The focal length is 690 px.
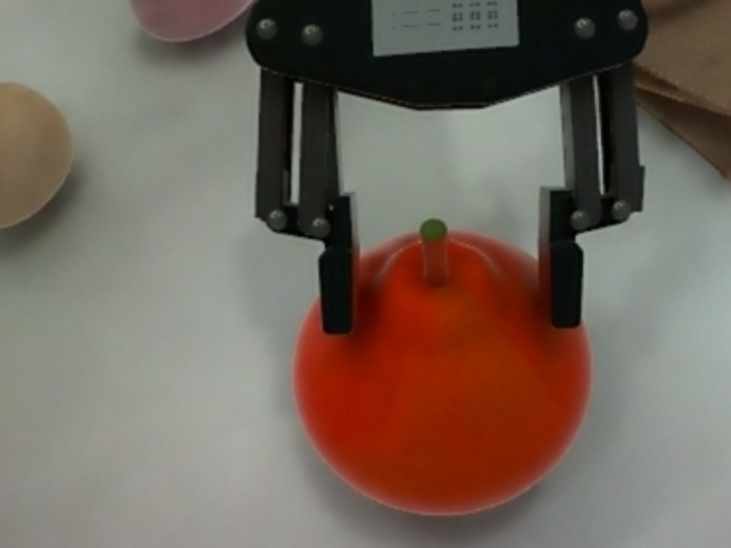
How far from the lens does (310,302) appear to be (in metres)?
0.252

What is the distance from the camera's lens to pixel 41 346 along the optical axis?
251 millimetres

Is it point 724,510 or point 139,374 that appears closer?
point 724,510

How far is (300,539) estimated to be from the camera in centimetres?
21.1

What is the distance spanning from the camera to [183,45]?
0.327 meters

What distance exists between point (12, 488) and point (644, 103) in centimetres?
30.2

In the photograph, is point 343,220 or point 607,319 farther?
point 607,319

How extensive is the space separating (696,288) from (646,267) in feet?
0.071

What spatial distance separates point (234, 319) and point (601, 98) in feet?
0.508

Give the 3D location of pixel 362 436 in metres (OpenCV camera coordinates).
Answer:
(-0.001, 0.041, 0.169)

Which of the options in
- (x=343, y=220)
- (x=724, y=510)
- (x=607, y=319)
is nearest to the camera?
(x=343, y=220)

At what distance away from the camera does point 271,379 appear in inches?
9.41

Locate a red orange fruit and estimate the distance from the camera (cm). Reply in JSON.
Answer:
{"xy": [434, 309], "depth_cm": 15.3}

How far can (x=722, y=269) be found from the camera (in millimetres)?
242

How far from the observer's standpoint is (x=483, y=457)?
16.3cm

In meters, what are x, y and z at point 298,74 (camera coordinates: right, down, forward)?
(-0.015, -0.043, 0.145)

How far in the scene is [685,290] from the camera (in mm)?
240

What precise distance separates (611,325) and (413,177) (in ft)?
0.323
